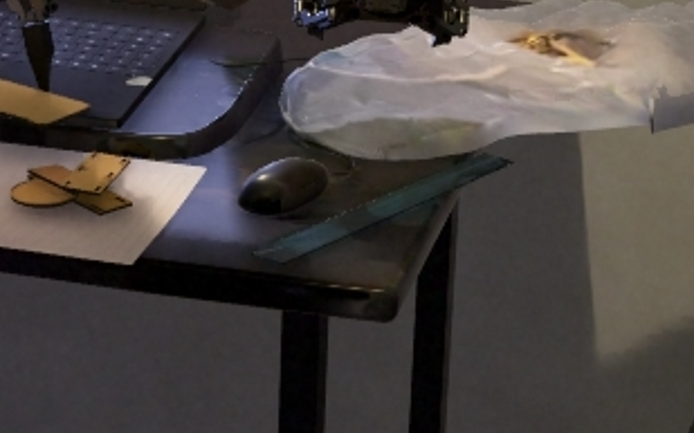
Prompt: Give the depth of pixel (39,227) relative to the camera.
a: 2.2m
b: 4.1m
Response: a

Prompt: What is the distance between the camera and the translucent white plastic bag @ (612,86)?
a: 2.4m
b: 4.6m
Response: a

Prompt: Report the depth value at the notched tan panel @ (7,95).
a: 2.2m
b: 1.2m
c: 4.2m
d: 8.0m
Response: a

Prompt: the depth at pixel (475,84)?
a: 0.5m
b: 0.3m
c: 1.1m
d: 2.4m
Response: d

Prompt: I want to know how far the black computer mouse @ (284,196) is from the camera.
a: 4.1m
b: 1.2m
c: 2.2m
d: 7.5m
Response: c

